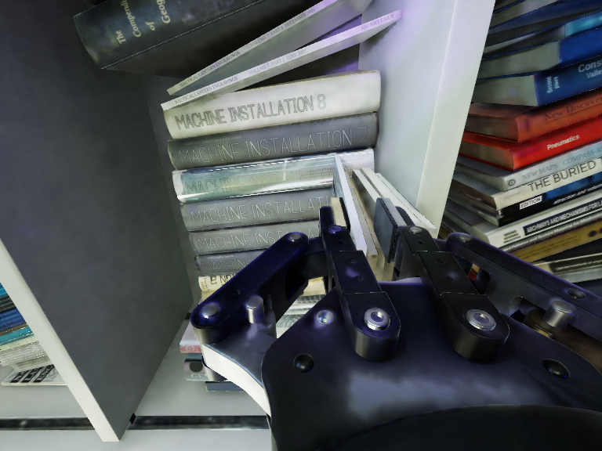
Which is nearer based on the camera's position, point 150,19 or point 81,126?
point 150,19

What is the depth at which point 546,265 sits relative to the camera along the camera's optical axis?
15.33 inches

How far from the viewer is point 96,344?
351 millimetres

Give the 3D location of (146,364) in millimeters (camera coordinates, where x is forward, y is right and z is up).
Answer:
(463, -265, -238)

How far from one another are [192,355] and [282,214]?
26.3 cm

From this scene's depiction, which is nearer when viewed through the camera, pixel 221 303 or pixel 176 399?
pixel 221 303

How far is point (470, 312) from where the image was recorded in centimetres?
6.9

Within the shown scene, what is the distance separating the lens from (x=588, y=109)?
12.23 inches

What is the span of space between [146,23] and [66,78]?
162mm

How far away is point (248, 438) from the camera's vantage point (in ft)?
1.328

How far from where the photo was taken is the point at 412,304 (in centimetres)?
8.4

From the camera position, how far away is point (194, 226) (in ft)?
1.241

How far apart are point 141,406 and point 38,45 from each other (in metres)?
0.513

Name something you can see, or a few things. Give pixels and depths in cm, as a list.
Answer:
- white volume (325, 98): 30.5 cm
- thin journal (212, 89): 26.8 cm
- thin blue book (578, 21): 25.9 cm

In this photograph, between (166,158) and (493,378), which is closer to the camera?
(493,378)

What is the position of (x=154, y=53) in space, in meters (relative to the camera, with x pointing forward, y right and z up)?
(0.252, -0.137, 0.160)

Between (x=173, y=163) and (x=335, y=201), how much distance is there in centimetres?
26.6

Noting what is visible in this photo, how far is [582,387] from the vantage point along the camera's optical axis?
61 millimetres
